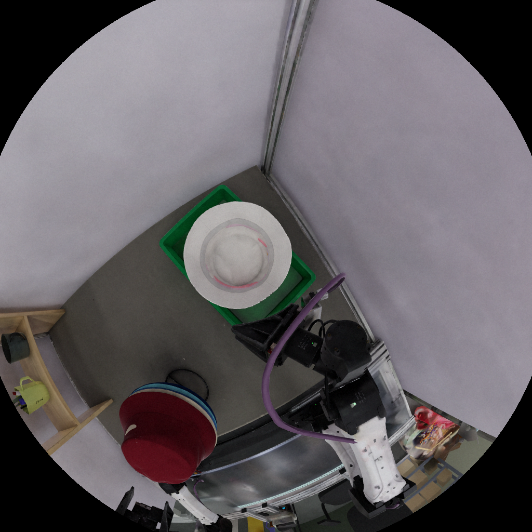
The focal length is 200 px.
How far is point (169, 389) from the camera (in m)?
0.344
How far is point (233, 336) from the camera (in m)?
0.543
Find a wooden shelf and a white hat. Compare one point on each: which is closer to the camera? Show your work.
Wooden shelf: at (51, 315), depth ~ 40.5 cm
White hat: at (217, 248), depth ~ 53.1 cm
Compare the depths: 40.5 < 53.1
Closer to the camera: wooden shelf
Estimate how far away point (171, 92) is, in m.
0.214
